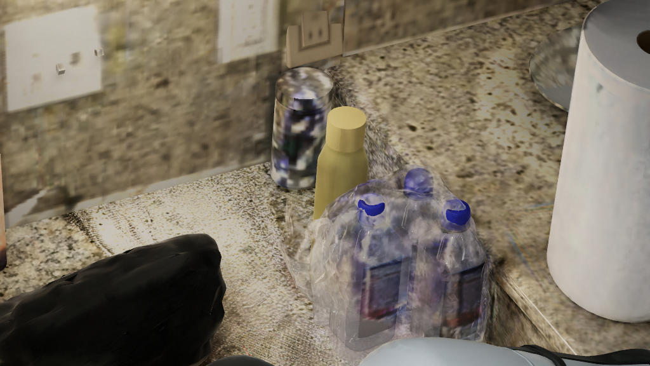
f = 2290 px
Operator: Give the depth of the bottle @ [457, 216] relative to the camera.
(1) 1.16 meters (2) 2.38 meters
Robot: (2) 2.38 meters
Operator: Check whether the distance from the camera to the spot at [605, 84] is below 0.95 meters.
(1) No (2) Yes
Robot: (1) No
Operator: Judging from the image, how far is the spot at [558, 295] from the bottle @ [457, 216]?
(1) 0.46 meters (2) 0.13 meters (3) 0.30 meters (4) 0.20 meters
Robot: (2) 0.13 meters
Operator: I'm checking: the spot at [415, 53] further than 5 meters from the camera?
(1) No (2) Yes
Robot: (1) No
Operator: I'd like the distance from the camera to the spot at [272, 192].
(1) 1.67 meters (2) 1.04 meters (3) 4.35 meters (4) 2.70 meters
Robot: (4) 2.70 meters
